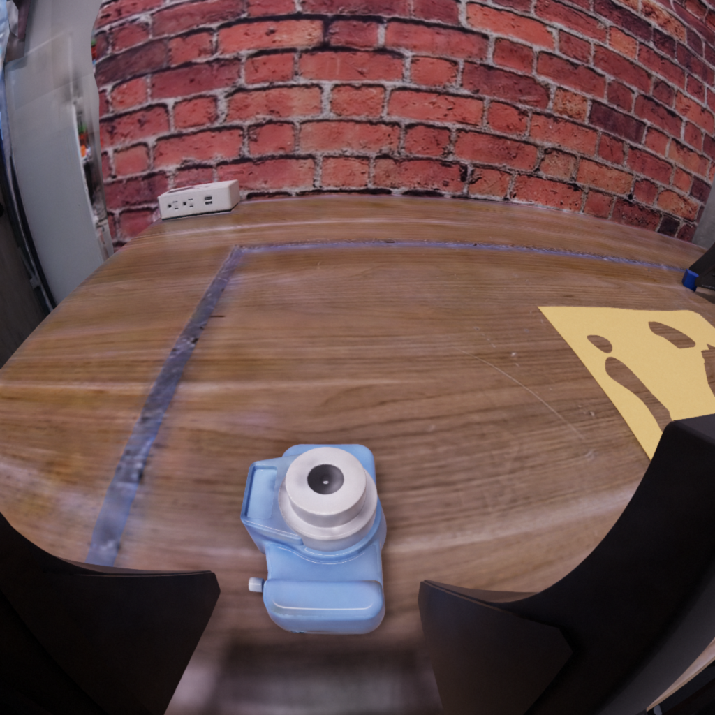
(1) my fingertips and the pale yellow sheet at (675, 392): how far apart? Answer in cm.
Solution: 30.3
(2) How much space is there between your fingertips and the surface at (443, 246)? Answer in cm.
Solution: 40.0
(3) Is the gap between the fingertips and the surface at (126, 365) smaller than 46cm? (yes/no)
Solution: Yes
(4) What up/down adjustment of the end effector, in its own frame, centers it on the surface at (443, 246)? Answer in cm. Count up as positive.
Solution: 15.3
